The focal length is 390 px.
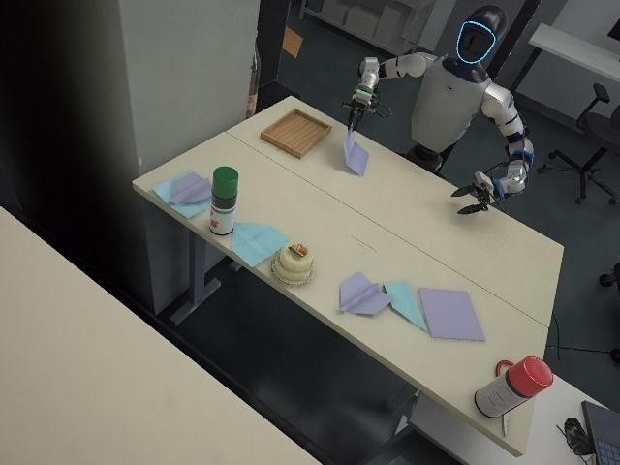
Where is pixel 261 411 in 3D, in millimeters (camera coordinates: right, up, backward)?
(-186, -678, -1488)

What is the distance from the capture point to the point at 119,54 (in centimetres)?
85.2

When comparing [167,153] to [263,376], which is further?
[263,376]

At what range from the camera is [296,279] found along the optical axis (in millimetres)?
949

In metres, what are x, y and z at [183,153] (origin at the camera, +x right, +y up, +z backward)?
(-0.384, 0.240, -1.190)

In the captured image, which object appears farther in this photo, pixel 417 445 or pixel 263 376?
pixel 263 376

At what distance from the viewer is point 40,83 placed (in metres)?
1.105

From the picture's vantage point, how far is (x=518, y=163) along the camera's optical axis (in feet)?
4.089

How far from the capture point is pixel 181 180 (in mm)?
1101

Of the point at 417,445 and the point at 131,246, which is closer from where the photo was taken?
the point at 417,445

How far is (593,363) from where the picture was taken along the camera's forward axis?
78.85 inches

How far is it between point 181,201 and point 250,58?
0.516 meters

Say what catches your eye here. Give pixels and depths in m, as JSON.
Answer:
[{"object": "pale yellow cake-shaped ornament", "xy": [296, 259], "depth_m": 0.928}, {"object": "flat purple paper", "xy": [441, 305], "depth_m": 1.014}, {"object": "purple folded paper", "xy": [191, 186], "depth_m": 1.095}, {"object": "light blue folded paper", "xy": [250, 235], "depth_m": 1.026}]

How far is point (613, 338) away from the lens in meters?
2.152

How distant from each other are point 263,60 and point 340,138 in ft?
1.449

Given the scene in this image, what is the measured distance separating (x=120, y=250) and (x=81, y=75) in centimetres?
67.7

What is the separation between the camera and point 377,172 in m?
1.350

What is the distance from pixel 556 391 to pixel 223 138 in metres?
1.249
